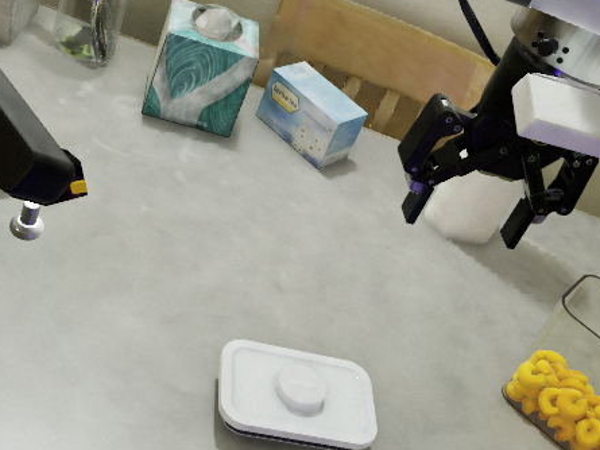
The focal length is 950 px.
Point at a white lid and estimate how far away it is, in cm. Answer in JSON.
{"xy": [310, 400], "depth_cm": 91.2}
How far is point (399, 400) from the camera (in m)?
1.020
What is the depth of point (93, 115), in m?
1.194
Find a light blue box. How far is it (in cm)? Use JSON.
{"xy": [318, 107], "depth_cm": 126.3}
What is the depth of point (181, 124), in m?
1.250
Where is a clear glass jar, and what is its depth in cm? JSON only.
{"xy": [86, 31], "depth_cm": 123.1}
